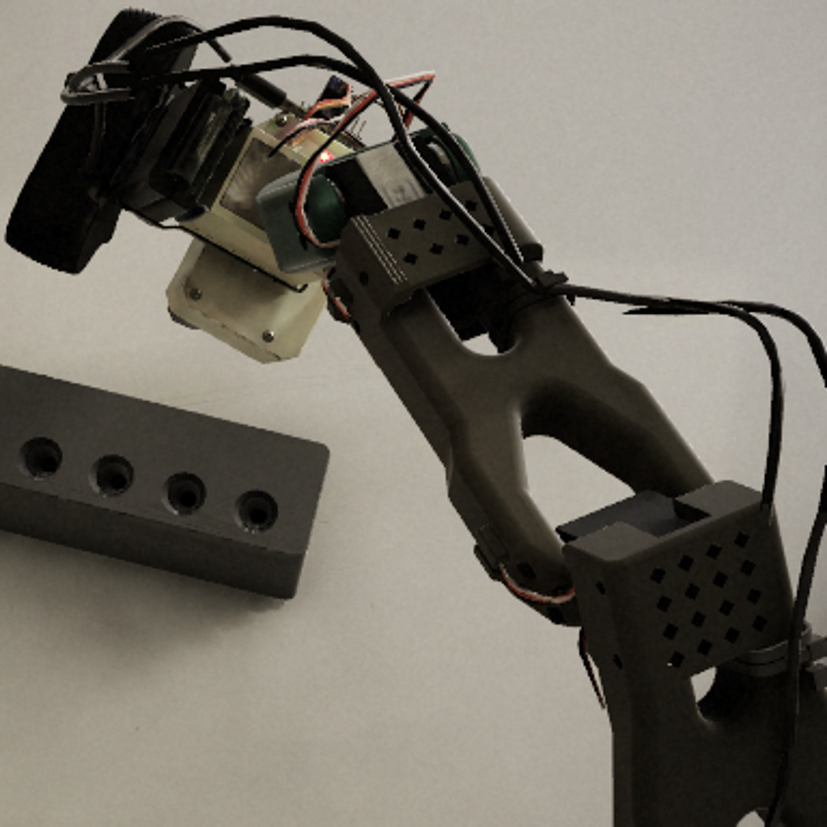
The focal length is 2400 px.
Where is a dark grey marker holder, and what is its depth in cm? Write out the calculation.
Position in the image: (149, 464)
Edges: (94, 553), (133, 396)
Span in pixels = √((133 - 94)² + (553 - 396)²) = 162 px
Physical span ≈ 5.8 cm
Distance from the camera = focal length × physical span / span in pixels = 2400 × 5.8 / 162 = 85.9 cm
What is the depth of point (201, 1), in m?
1.01
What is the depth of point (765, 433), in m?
0.93
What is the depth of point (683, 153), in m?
0.99
